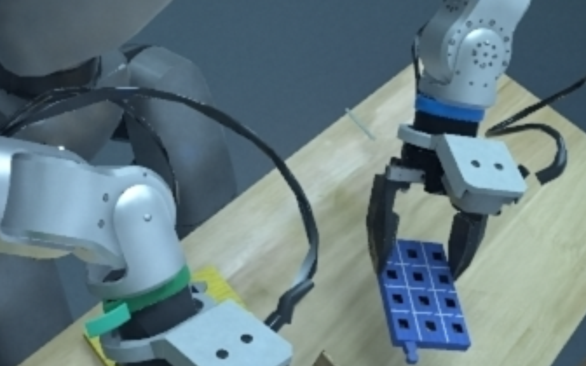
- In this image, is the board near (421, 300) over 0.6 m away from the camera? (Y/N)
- Y
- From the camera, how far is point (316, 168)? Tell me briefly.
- Roughly 0.900 m.
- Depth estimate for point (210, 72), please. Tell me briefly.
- It's roughly 1.943 m from the lens.
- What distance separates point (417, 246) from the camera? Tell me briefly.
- 0.771 m, roughly.
